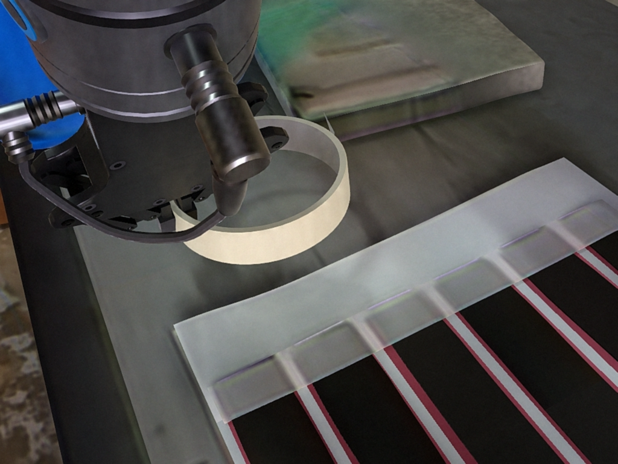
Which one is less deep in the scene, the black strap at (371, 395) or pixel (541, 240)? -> the black strap at (371, 395)
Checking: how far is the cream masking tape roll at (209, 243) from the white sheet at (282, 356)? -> 0.056m
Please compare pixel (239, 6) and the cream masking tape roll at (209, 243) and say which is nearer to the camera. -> pixel (239, 6)
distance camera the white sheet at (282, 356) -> 0.277m
